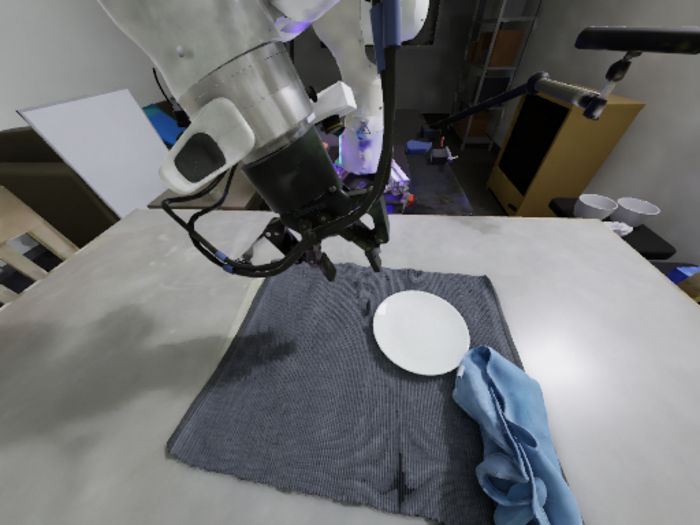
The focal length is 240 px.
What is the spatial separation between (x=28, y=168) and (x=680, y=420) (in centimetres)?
229.4

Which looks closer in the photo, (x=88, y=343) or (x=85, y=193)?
(x=88, y=343)

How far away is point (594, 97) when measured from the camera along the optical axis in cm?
48.9

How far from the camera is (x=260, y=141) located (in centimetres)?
16.6

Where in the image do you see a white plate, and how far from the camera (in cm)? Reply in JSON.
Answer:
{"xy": [419, 335], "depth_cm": 35.0}

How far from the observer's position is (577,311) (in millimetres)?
387

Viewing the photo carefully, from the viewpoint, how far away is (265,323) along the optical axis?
1.253ft

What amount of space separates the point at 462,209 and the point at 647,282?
0.364m

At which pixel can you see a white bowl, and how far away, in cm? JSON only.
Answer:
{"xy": [633, 215], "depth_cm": 104.3}

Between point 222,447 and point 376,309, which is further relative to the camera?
point 376,309

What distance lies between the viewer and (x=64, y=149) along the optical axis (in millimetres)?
1111

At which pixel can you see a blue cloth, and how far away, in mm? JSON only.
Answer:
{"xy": [536, 477], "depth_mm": 210}

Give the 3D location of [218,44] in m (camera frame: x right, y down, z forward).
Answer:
(-0.075, -0.125, 0.135)

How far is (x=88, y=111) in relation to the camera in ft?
3.962

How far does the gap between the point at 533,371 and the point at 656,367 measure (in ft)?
0.545

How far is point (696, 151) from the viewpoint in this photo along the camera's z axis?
1024mm

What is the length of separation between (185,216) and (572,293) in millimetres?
865

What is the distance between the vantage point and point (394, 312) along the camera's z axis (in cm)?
38.2

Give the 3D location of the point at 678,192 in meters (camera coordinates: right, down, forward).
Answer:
(1.493, -0.320, 1.076)

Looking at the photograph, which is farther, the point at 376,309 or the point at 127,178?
the point at 127,178
